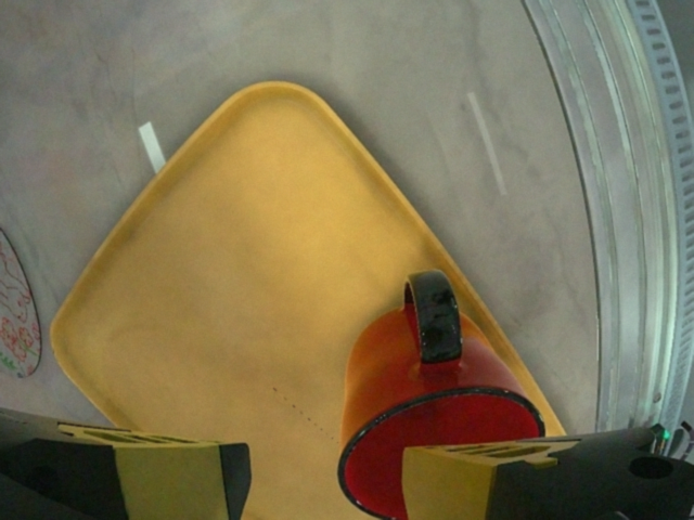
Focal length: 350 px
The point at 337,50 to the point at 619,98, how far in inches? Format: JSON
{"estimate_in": 7.1}
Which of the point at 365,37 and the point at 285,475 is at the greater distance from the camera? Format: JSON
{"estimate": "point at 285,475"}
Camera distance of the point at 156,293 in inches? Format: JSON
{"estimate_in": 7.6}
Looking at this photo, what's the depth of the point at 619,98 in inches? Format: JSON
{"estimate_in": 6.4}
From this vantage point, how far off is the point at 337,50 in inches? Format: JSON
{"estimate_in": 6.4}
